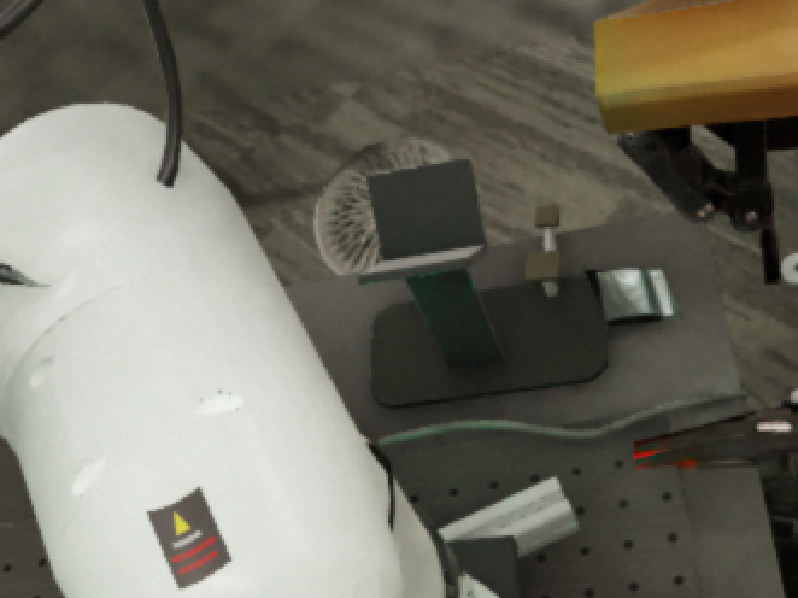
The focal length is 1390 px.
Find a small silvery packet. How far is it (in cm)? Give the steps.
Location: (611, 288)
Edges: (595, 298), (672, 292)
Apparent size = √((672 − 595)² + (298 − 292)²) = 77 px
Actual size ≈ 4.9 cm
Distance from the camera = focal length × actual size ÷ apparent size = 1390 × 4.9 ÷ 77 = 88.5 cm
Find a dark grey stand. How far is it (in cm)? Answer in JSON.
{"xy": [548, 321], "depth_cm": 91.0}
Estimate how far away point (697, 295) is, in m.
0.893
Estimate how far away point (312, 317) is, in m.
0.980
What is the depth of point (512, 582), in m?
0.765
